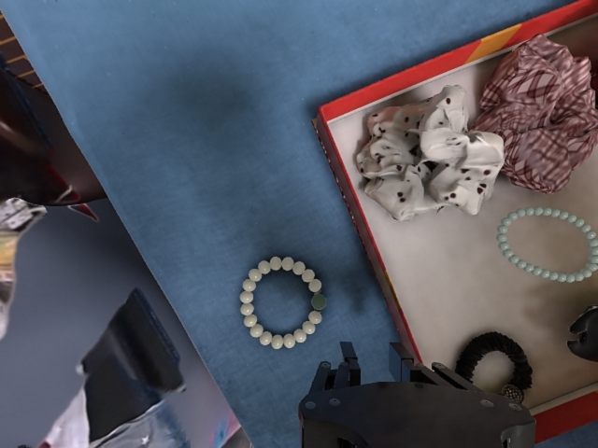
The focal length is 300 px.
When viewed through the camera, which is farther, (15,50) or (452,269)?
(15,50)

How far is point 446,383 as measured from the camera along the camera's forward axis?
141 mm

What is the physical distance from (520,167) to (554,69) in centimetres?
6.1

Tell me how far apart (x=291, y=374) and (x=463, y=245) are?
165 mm

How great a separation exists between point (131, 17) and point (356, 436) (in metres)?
0.301

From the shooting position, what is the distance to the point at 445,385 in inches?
5.47

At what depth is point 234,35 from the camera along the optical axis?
228 millimetres

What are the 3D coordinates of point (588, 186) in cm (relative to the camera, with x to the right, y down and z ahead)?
(21.7, -2.8, 22.3)

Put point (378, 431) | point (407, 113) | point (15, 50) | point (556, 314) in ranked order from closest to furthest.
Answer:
point (378, 431) → point (407, 113) → point (556, 314) → point (15, 50)

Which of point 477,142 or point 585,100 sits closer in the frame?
point 477,142

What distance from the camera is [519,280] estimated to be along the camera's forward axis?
22.5cm

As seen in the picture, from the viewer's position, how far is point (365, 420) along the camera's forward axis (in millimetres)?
107

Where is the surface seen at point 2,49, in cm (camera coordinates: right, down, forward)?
(-68.1, -40.2, 68.4)

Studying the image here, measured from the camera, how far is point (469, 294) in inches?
8.89

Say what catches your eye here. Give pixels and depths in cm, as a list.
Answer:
- black hair tie (488, 343): 21.9 cm
- pale bead bracelet (562, 276): 21.8 cm
- plaid scrunchie (549, 134): 19.3 cm
- white spotted scrunchie (407, 168): 19.2 cm
- white bead bracelet (249, 320): 22.1 cm

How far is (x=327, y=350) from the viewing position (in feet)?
0.758

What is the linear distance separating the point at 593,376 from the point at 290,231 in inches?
10.04

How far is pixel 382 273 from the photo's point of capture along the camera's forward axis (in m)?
0.202
